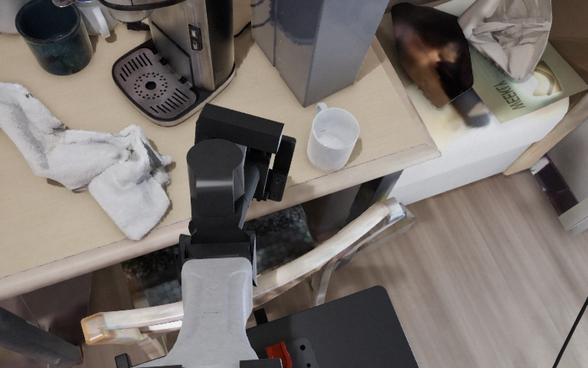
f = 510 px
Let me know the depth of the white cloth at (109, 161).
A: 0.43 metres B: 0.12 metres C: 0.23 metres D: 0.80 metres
D
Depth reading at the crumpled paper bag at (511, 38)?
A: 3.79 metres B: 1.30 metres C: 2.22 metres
B
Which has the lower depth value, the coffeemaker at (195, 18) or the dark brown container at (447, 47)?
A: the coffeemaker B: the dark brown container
A
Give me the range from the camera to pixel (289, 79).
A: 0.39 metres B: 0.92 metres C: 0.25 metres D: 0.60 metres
B
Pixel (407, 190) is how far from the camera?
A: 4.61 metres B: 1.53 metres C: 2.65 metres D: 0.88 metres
B
